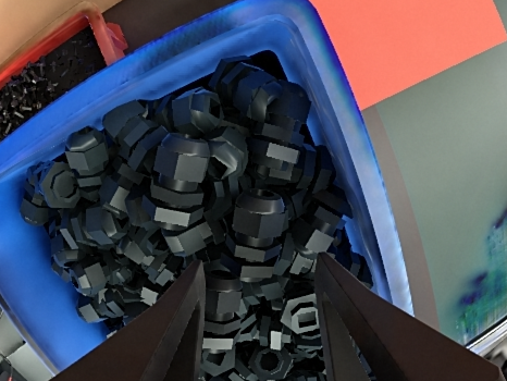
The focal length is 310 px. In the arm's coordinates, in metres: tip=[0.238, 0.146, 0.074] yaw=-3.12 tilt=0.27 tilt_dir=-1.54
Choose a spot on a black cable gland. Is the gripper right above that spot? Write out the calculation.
Black cable gland: at (264, 214)
Spot straight below the gripper: (259, 265)
Offset right in the picture ≈ 0.001 m
Offset up in the picture ≈ 0.022 m
Picture right, in the arm's axes = (cos(yaw), sin(yaw)) = (cos(-3.12), sin(-3.12)) = (-1.000, -0.022)
Picture up, in the arm's axes = (-sin(yaw), cos(yaw)) = (0.022, -1.000)
Move = offset right × picture right + offset up × picture up = 0.001 × (-1.000, -0.022) + 0.022 × (0.022, -1.000) = (-0.001, -0.022) m
New position = tip + move = (0.238, 0.146) + (-0.001, -0.022) = (0.237, 0.124) m
Length of the move = √((-0.001)² + (-0.022)²) = 0.022 m
Lined up (within 0.02 m)? 0.022 ≥ 0.02, so no
